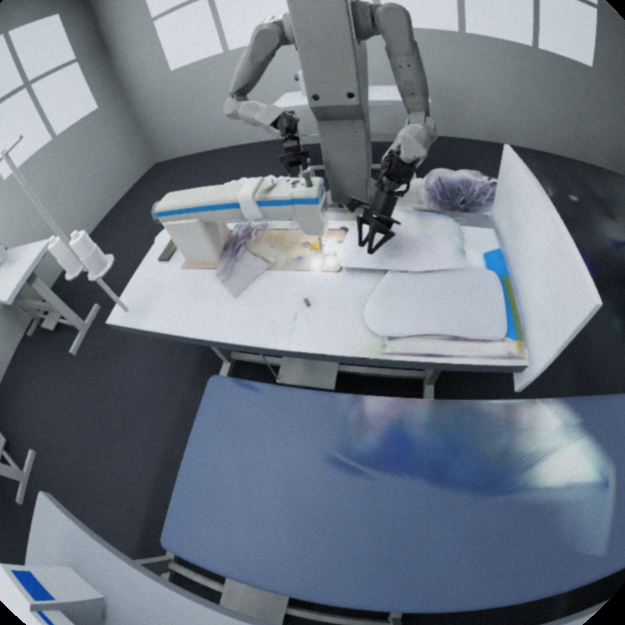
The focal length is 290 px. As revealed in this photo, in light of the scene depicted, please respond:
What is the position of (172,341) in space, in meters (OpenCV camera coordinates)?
(-0.851, 0.184, 1.647)

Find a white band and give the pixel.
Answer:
(247, 196)

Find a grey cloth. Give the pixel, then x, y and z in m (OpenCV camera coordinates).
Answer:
[239, 279], at (-0.205, -0.091, 0.800)

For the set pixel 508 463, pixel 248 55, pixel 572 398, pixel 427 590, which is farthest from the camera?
pixel 248 55

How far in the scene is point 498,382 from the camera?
1204 millimetres

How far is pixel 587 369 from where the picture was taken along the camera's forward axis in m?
1.096

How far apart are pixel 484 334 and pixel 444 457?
0.922 ft

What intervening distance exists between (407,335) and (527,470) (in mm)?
409

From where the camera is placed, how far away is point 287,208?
65.7 cm

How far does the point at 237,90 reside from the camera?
963 millimetres

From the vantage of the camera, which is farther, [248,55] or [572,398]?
[248,55]

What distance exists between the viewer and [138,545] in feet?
3.136

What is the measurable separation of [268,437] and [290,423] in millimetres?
54

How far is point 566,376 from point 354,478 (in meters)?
1.394

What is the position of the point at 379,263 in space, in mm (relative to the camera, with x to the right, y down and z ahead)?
(173, -125, 736)

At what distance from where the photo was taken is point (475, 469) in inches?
18.31

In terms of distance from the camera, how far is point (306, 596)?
1.218ft

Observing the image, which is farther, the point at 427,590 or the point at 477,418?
the point at 477,418

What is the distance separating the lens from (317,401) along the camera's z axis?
60.9 cm
